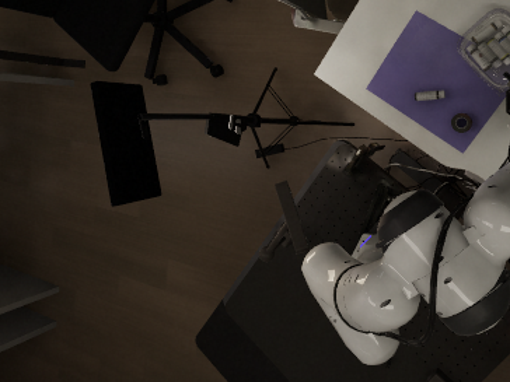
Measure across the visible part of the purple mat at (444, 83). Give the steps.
True size ≈ 32.5 cm
Edges: (391, 47), (491, 114)
Size in the image = √((491 − 391)² + (114 − 47)²) = 120 px
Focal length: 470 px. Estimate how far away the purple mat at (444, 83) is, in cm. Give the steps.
Depth = focal length × true size / size in the image = 470 × 32.5 / 120 = 127.3 cm
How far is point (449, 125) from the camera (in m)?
1.275
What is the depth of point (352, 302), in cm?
73.6
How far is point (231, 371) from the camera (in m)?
1.571
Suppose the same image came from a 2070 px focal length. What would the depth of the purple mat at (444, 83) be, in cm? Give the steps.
Depth = focal length × true size / size in the image = 2070 × 32.5 / 120 = 560.6 cm
